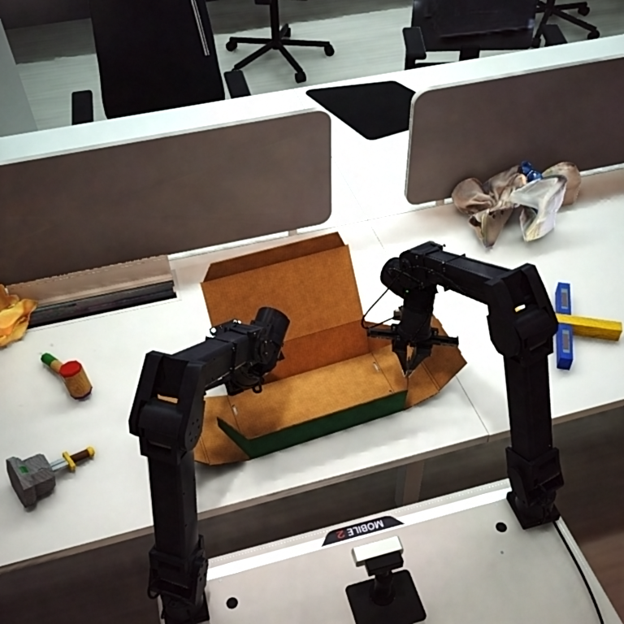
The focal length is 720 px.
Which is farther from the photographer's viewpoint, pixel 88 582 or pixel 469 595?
pixel 88 582

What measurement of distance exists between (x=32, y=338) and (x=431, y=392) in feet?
2.84

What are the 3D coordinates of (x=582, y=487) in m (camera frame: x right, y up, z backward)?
(0.795, -0.515, -2.125)

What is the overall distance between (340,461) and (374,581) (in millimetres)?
237

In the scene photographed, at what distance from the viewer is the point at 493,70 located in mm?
2390

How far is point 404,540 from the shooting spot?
4.004 feet

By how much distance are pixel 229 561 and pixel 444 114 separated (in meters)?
1.09

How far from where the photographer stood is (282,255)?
4.634ft

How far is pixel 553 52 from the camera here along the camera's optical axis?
247.0 cm

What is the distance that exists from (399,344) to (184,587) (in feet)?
1.84

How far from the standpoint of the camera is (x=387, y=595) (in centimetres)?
113.8

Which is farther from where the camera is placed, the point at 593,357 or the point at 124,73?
the point at 124,73

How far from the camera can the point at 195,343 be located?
5.102 ft

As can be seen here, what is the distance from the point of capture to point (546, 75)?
1.69m

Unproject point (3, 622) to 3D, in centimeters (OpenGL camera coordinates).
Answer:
(-80.5, -81.1, -188.5)

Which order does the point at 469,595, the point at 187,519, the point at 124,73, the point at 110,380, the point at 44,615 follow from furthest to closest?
the point at 124,73
the point at 44,615
the point at 110,380
the point at 469,595
the point at 187,519

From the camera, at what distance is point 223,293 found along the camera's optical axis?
4.606 feet
